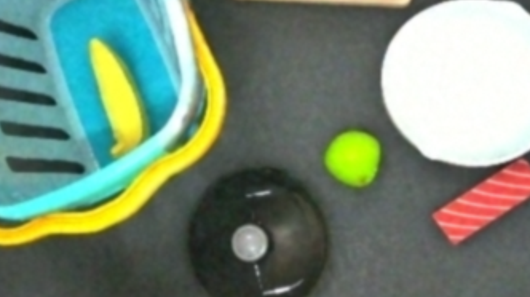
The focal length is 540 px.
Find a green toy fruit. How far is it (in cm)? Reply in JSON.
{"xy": [353, 158], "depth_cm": 37.9}
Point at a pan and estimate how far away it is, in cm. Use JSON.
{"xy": [457, 115], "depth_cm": 40.5}
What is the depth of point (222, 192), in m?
0.421
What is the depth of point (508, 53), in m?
0.403
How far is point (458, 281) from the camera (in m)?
0.385
